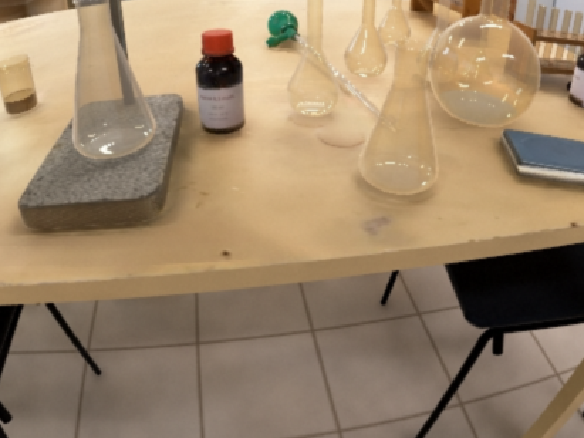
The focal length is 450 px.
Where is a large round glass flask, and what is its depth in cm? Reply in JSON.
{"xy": [486, 77], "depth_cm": 40.4}
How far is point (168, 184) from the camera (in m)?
0.36
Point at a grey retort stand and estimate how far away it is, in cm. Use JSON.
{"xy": [53, 201], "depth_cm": 31.0}
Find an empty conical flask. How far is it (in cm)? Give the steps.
Pixel: (391, 137)
Edge pixels: (399, 40), (399, 194)
Apparent size = 194 - 40 = 154 px
True size ≈ 11.7 cm
Depth = focal length · true size / apparent size = 450 · 11.7 / 154 = 34.2 cm
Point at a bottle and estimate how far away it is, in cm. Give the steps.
Pixel: (229, 107)
Edge pixels: (197, 96), (244, 92)
Apparent size = √((244 - 197)² + (96 - 92)²) = 47 px
True size ≈ 4.5 cm
Depth = focal length · true size / apparent size = 450 · 4.5 / 47 = 43.1 cm
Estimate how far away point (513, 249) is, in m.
0.32
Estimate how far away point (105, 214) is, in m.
0.31
